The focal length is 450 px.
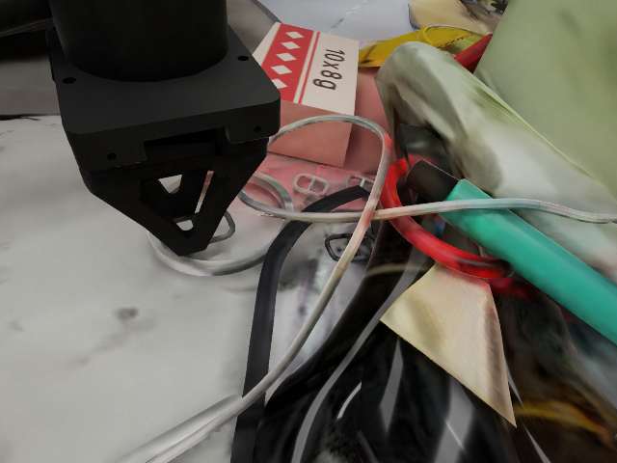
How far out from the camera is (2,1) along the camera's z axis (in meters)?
0.136

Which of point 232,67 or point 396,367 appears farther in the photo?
point 396,367

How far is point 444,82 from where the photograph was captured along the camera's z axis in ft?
0.763

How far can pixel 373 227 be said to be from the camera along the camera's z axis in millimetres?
296

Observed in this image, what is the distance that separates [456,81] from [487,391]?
15.1 centimetres

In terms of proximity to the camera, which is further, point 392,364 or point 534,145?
point 534,145

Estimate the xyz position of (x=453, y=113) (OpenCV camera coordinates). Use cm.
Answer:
(7.5, -6.1, 23.3)

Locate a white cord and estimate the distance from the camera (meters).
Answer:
[182,447], 0.173 meters

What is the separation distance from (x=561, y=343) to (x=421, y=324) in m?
0.060

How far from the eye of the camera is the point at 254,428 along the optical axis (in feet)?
0.599

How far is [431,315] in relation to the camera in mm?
188

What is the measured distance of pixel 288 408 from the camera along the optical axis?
18.2 cm

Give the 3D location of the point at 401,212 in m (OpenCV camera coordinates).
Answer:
(0.039, -0.008, 0.189)

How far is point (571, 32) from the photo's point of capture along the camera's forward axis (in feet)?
0.723

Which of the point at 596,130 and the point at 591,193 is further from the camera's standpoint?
the point at 596,130

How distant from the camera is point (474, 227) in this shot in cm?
19.2

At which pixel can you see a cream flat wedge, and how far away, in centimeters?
(438, 318), 18.7 centimeters

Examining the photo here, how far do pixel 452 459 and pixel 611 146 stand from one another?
182 mm

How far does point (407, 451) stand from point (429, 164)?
0.395ft
